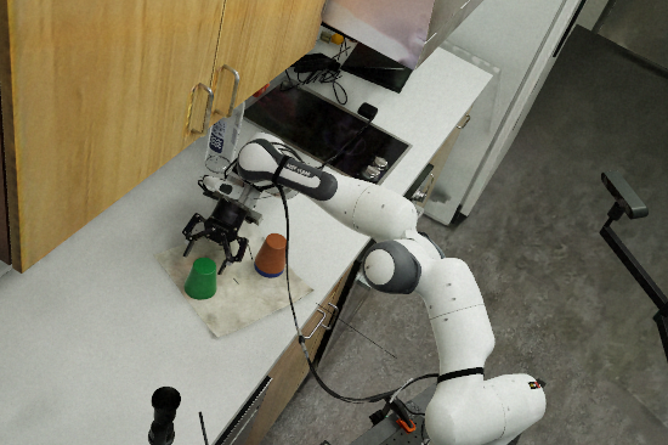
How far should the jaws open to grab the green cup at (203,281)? 7 cm
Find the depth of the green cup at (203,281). 169 cm
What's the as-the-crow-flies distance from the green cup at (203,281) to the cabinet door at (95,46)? 83 cm
